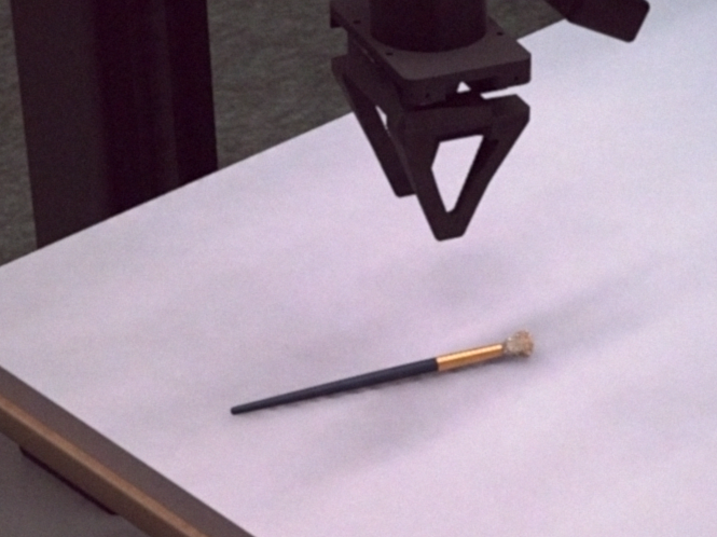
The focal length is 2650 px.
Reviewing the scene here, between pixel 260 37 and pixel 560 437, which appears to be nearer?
pixel 560 437

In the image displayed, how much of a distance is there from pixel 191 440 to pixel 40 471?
0.775 m

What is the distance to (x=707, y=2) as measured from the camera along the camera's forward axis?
1718 mm

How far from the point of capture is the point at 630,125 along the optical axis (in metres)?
1.572

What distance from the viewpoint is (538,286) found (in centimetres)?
141.5

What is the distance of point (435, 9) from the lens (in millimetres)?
1227

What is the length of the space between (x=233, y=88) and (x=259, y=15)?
0.660ft

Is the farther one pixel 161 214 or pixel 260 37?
pixel 260 37

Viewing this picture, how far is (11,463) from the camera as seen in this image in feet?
6.770

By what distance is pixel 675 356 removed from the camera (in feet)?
4.427

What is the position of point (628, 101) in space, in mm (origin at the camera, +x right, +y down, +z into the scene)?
(163, -101, 1599)

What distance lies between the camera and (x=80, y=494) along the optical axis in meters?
2.020

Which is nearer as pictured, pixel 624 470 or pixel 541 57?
pixel 624 470

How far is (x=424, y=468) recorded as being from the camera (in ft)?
4.168

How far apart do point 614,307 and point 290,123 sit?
1.628 metres

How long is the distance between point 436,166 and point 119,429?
312 millimetres

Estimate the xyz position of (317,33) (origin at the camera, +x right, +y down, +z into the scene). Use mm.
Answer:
(-49, -283, 3198)
